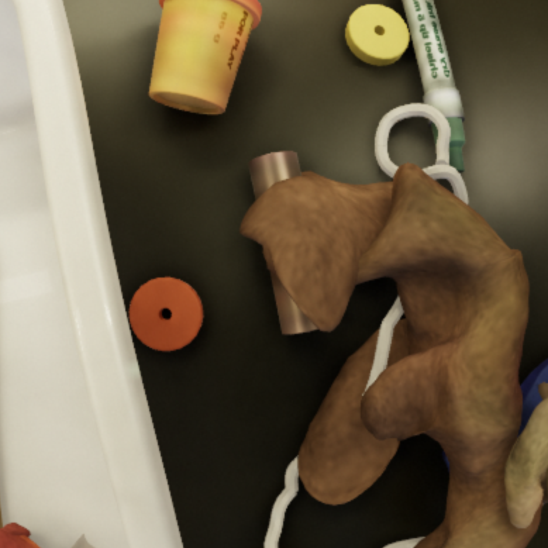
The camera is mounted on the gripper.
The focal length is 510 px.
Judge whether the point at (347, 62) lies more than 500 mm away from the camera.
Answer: No
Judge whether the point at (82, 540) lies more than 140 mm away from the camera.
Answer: Yes
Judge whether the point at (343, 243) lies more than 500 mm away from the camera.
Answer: No
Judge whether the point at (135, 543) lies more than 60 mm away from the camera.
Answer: Yes
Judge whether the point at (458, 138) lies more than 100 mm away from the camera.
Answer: Yes
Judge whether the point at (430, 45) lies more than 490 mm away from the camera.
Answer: No
